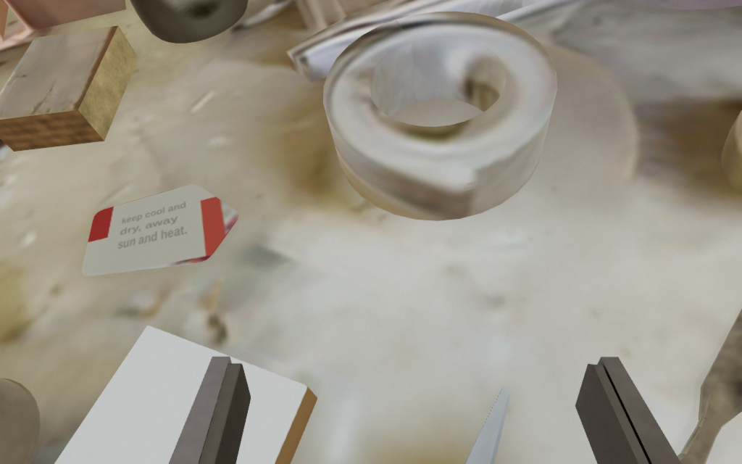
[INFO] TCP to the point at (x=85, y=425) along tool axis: 4 centimeters
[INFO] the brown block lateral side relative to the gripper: Left
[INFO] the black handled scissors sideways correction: Right 4 centimeters
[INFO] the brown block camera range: 32 centimeters
